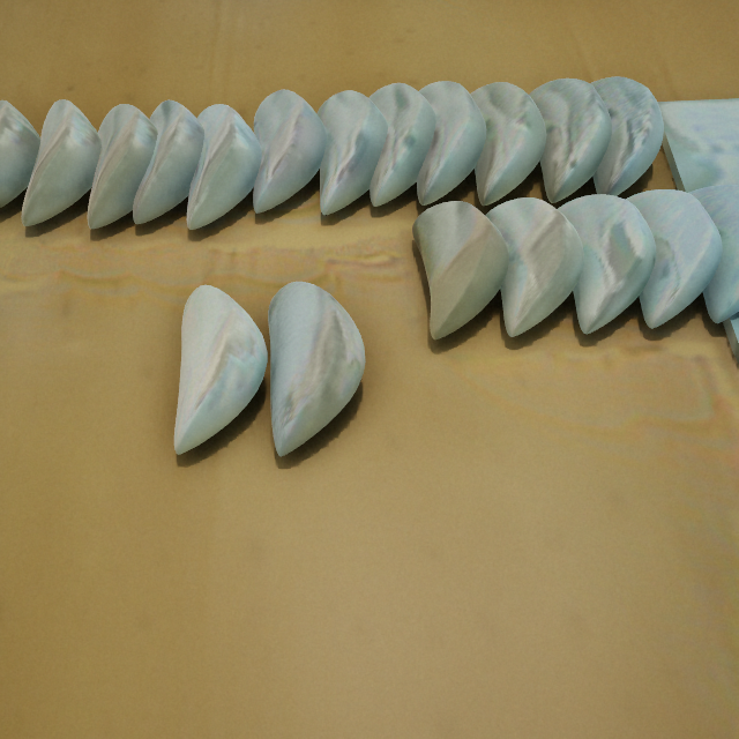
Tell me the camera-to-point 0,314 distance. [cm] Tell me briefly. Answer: Roughly 21.6cm.
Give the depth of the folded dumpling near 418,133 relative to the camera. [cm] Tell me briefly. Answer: It's 23.1cm away.
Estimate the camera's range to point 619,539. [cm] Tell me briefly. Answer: Close to 17.2cm.
